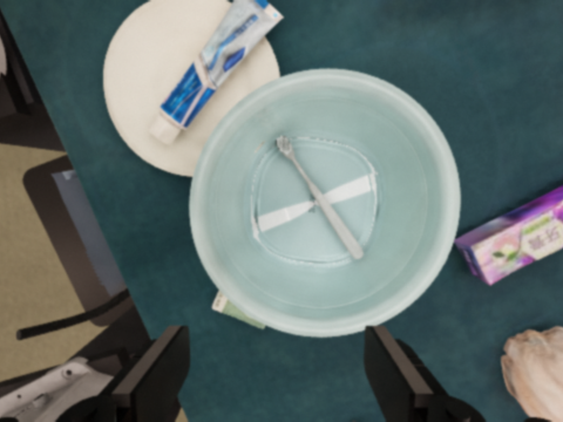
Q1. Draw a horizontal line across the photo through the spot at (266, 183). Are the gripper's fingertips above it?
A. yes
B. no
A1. B

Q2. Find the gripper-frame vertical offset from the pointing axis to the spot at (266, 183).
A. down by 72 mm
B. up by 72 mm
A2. B

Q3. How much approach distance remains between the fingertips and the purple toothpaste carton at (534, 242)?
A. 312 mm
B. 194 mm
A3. B

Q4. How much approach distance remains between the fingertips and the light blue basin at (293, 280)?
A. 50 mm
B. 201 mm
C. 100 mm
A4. B

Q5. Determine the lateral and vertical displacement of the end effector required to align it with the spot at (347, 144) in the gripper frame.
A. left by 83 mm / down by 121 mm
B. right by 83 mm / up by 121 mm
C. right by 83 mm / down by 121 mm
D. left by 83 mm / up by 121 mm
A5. B

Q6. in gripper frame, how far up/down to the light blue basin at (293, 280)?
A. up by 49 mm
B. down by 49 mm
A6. B

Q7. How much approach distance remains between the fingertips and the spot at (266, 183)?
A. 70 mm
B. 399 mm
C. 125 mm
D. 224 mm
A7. D

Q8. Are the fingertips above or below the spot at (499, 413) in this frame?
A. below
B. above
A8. B

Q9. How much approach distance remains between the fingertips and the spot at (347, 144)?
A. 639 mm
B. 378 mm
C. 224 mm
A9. C

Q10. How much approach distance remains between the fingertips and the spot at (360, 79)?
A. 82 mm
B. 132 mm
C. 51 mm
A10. B

